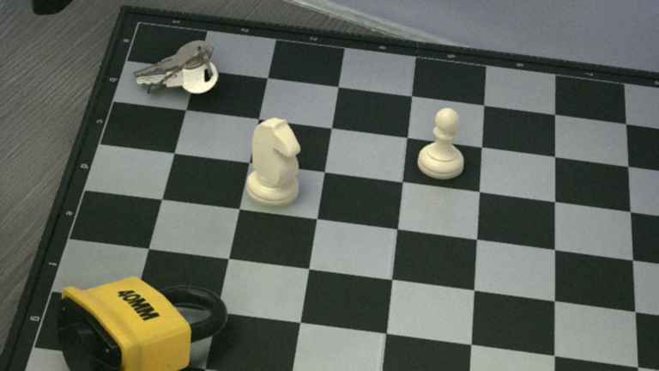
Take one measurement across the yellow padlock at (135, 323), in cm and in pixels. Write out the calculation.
Physical size ≈ 6.8 cm
Endpoints: (57, 323), (225, 323)
Apparent size = 225 - 57 = 168 px
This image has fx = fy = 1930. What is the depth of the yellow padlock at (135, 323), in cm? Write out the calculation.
Distance = focal length · physical size / apparent size = 1930 · 6.8 / 168 = 78.1 cm
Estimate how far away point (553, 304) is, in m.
0.835
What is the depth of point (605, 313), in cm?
83.3
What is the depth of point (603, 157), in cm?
92.4
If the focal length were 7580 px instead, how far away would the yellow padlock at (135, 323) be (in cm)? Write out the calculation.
Distance = focal length · physical size / apparent size = 7580 · 6.8 / 168 = 306.8 cm
